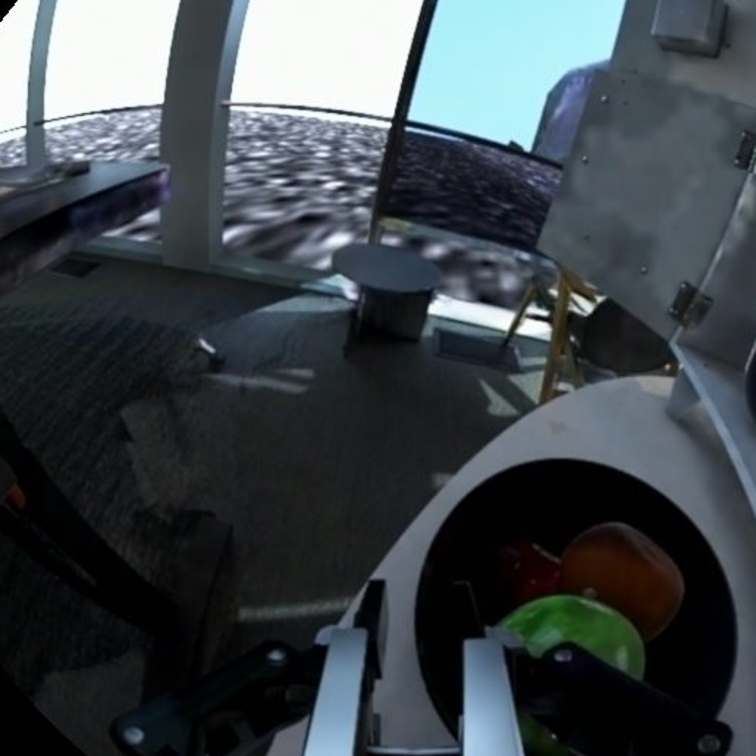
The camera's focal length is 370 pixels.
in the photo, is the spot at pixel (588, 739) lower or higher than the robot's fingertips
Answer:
Lower.
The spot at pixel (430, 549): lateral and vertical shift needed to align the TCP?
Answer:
Right by 0.4 cm, then up by 1.8 cm.
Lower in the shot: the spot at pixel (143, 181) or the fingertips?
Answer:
The fingertips.
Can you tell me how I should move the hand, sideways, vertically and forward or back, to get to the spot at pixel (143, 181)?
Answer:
Left by 17.1 cm, then up by 19.8 cm, then forward by 3.8 cm.
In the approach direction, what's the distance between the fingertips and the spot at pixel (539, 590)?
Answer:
About 2.6 cm.
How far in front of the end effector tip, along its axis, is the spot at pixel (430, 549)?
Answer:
About 1.0 cm.
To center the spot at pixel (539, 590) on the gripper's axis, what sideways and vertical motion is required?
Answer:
Right by 5.6 cm, then down by 2.0 cm.
